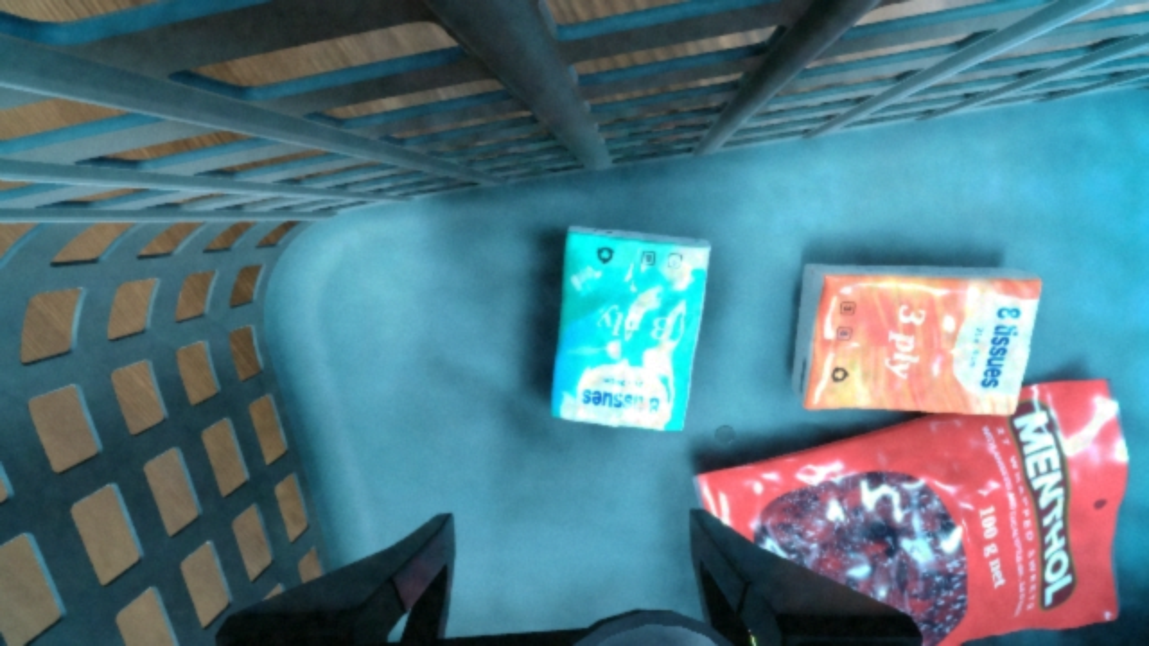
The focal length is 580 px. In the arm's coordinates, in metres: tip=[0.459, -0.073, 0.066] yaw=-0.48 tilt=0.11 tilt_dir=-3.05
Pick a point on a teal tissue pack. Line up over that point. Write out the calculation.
Teal tissue pack: at (629, 361)
Going straight down, the gripper lands at: (591, 419)
Offset right in the picture ≈ 0.015 m
Offset up in the picture ≈ 0.036 m
Picture right, in the arm's axes = (cos(yaw), sin(yaw)) = (cos(-0.48), sin(-0.48)) = (0.887, -0.462)
Picture up, in the arm's axes = (-sin(yaw), cos(yaw)) = (0.462, 0.887)
Move = offset right × picture right + offset up × picture up = 0.015 × (0.887, -0.462) + 0.036 × (0.462, 0.887) = (0.030, 0.025) m
Target = tip + move = (0.459, -0.073) + (0.030, 0.025) = (0.489, -0.048) m
Length of the move = √(0.030² + 0.025²) = 0.039 m
Already lined up (within 0.02 m)? 0.039 ≥ 0.02, so no
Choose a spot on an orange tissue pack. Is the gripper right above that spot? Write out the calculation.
Orange tissue pack: at (907, 349)
Going straight down, the gripper lands at: (591, 419)
Offset right in the picture ≈ 0.111 m
Offset up in the picture ≈ 0.043 m
Picture right, in the arm's axes = (cos(yaw), sin(yaw)) = (cos(-0.48), sin(-0.48)) = (0.887, -0.462)
Picture up, in the arm's axes = (-sin(yaw), cos(yaw)) = (0.462, 0.887)
Move = offset right × picture right + offset up × picture up = 0.111 × (0.887, -0.462) + 0.043 × (0.462, 0.887) = (0.118, -0.013) m
Target = tip + move = (0.459, -0.073) + (0.118, -0.013) = (0.577, -0.086) m
Length of the move = √(0.118² + (-0.013)²) = 0.119 m
Lined up (within 0.02 m)? 0.119 ≥ 0.02, so no
